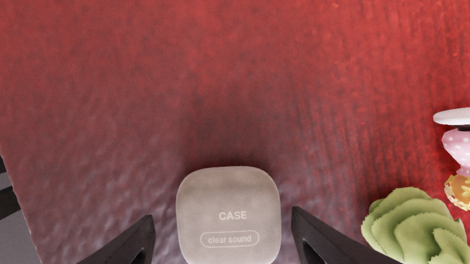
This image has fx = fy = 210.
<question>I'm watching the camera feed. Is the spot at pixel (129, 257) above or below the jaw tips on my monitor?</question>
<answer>below</answer>
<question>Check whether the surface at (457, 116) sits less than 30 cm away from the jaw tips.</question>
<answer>yes</answer>
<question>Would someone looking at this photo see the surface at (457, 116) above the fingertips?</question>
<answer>yes</answer>
